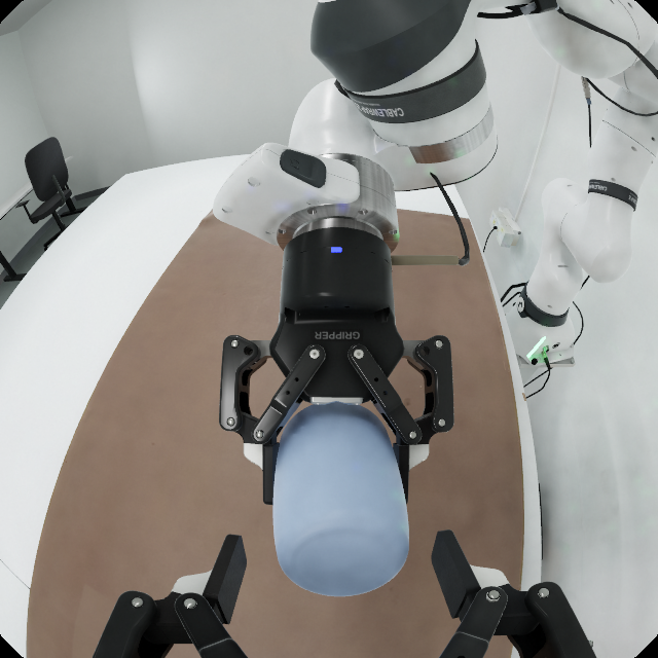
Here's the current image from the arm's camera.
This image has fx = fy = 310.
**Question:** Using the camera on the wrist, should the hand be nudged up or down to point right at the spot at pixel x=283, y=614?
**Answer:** down

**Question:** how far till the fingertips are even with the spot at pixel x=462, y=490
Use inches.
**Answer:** 9.6 inches

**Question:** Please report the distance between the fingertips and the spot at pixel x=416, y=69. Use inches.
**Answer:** 9.4 inches

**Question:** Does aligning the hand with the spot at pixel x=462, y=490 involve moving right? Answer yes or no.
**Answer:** yes

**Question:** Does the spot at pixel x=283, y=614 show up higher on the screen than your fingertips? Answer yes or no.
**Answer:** no

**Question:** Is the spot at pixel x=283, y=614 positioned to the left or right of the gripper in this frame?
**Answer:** left

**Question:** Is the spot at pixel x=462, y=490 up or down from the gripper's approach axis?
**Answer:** down

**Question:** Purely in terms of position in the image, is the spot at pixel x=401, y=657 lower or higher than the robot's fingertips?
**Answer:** lower

